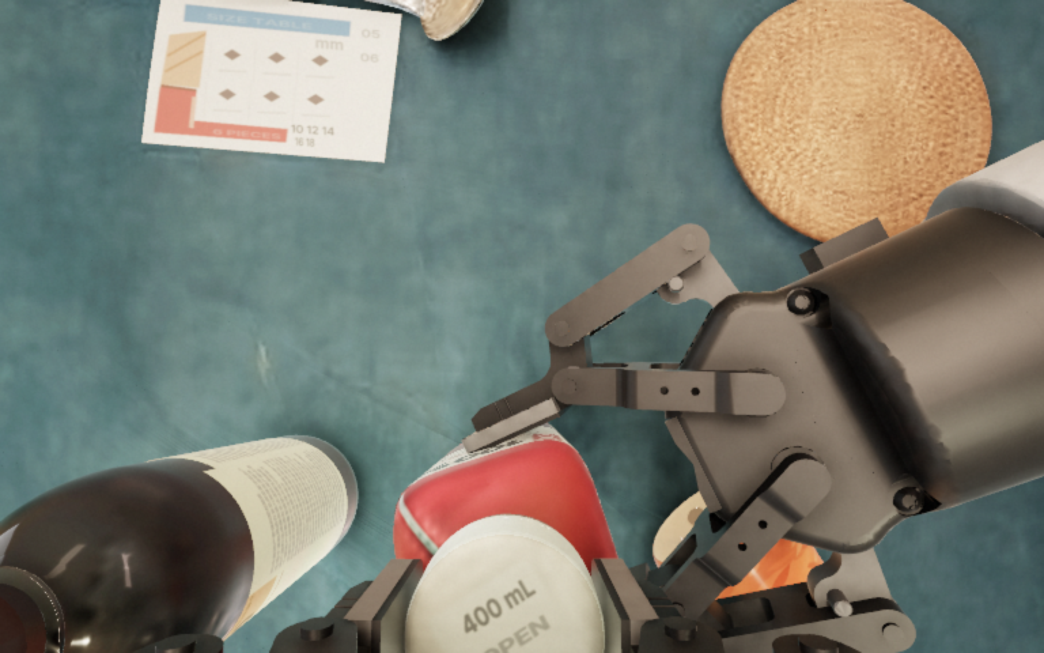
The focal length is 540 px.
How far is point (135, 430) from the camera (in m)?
0.295
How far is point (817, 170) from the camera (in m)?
0.307
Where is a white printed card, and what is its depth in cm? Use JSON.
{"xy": [263, 98], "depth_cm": 31.7}
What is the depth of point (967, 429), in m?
0.126
